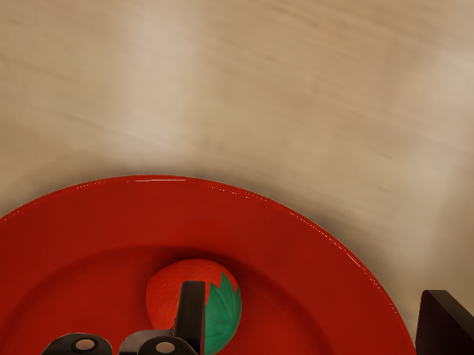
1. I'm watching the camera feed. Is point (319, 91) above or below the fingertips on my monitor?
Above.
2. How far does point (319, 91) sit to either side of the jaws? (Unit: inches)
Right: 0.7 inches.
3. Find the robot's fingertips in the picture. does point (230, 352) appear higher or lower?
Lower.
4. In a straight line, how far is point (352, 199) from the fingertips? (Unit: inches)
4.0 inches.
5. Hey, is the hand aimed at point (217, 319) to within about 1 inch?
No.
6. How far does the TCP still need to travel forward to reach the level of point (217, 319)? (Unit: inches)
2.1 inches.
